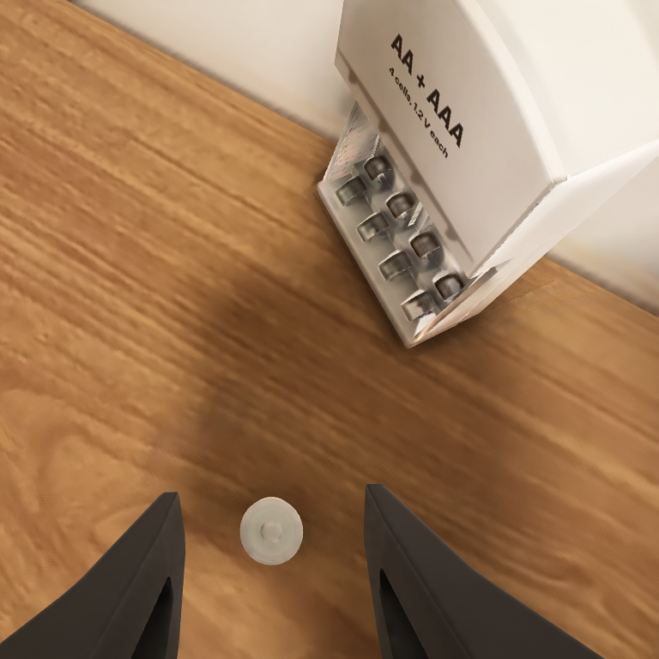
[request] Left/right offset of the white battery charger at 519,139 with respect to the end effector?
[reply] 1.6 in right
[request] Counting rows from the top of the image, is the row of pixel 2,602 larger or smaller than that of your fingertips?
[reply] larger
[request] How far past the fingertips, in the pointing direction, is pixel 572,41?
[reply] 0.8 in
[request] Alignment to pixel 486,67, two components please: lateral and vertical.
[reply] 1.4 in right / 3.0 in up
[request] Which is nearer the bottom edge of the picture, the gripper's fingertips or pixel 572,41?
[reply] the gripper's fingertips
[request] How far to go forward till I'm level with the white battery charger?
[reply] 0.6 in
